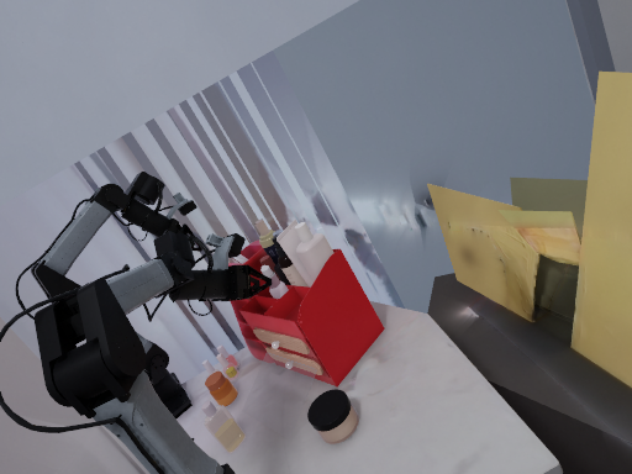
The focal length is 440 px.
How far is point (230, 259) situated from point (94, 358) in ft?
2.060

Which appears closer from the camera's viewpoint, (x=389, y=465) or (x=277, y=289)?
(x=389, y=465)

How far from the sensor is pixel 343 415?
76.1 cm

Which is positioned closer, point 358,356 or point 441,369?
point 441,369

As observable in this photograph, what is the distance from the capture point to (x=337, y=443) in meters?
0.775

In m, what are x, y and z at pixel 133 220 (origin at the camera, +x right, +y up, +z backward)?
(-0.455, 0.042, -1.112)

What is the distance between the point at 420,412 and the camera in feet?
2.442

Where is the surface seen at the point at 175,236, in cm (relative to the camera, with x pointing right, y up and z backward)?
(-26.7, 0.1, -84.9)

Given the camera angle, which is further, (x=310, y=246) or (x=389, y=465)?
(x=310, y=246)

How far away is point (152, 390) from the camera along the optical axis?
1.846ft

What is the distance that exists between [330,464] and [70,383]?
44.2 centimetres

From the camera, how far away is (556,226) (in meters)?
0.829

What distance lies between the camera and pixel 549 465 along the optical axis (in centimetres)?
57.1

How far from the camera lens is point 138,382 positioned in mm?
538

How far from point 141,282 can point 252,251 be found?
1.663ft

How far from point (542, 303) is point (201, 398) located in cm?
83.3

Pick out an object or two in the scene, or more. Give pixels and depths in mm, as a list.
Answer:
- white bottle (316, 256): 882 mm
- yellow-orange paper (563, 241): 832 mm
- round black-lidded jar (336, 435): 764 mm
- orange jar (230, 394): 1027 mm
- red organizer (315, 336): 870 mm

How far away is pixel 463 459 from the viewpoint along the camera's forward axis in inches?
25.03
